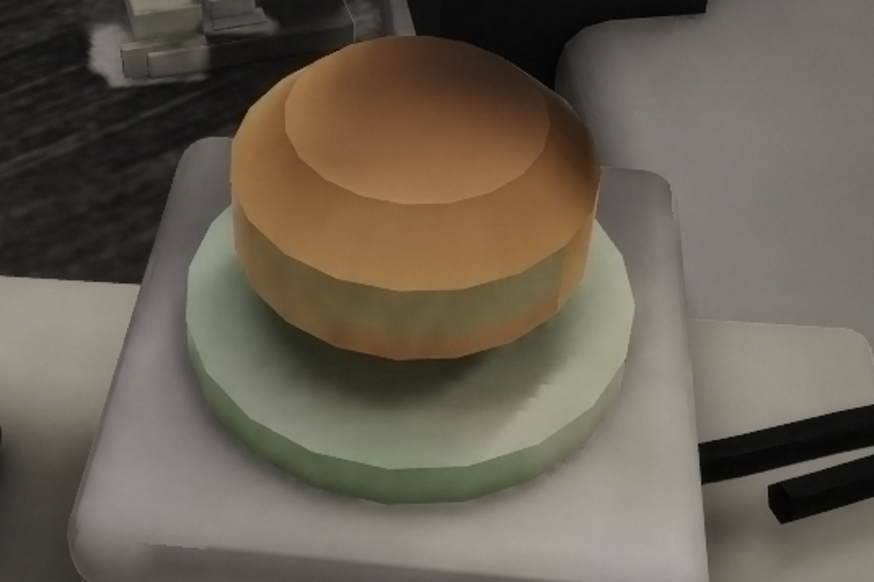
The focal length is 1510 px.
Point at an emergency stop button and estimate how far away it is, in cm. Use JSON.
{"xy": [410, 264], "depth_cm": 14.7}
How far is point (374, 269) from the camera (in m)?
0.148
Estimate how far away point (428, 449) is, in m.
0.157
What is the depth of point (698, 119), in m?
0.716
